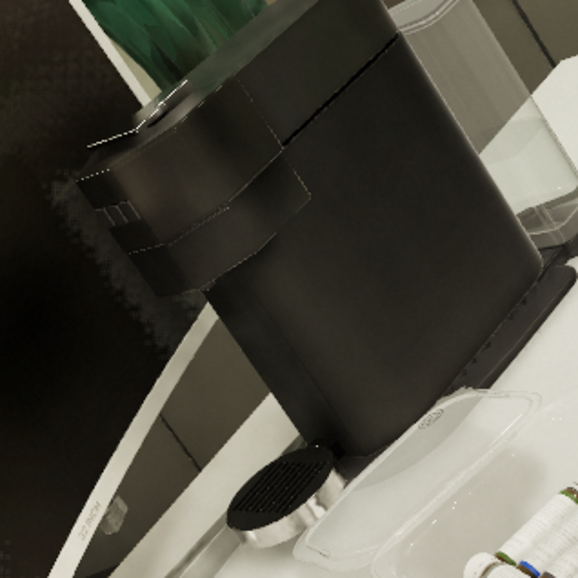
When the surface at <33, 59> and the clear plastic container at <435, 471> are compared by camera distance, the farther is the surface at <33, 59>.
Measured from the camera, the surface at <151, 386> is 107.2 centimeters away.
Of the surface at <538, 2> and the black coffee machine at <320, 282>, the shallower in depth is the black coffee machine at <320, 282>.
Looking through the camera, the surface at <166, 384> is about 108.5 centimeters away.
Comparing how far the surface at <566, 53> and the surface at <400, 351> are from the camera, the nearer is the surface at <400, 351>.
